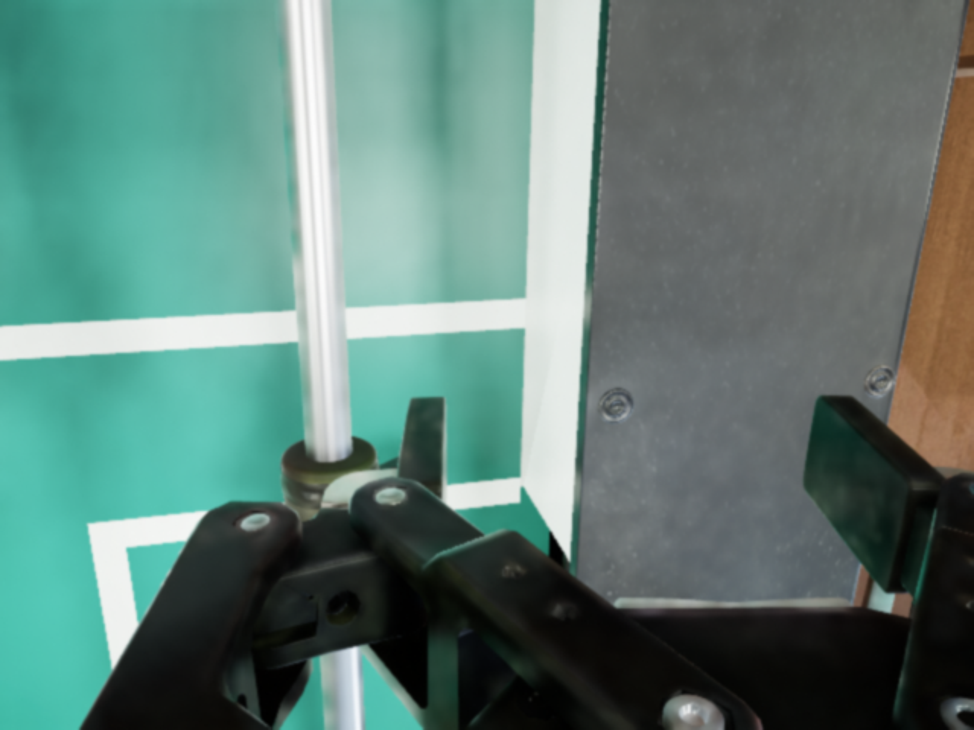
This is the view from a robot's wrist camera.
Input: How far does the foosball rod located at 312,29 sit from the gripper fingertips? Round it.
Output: 14 centimetres
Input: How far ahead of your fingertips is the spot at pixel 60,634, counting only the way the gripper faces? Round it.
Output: 14 centimetres
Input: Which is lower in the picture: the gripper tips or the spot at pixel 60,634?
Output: the spot at pixel 60,634
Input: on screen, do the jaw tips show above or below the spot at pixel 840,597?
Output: above
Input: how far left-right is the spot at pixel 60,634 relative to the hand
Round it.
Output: 21 centimetres to the left
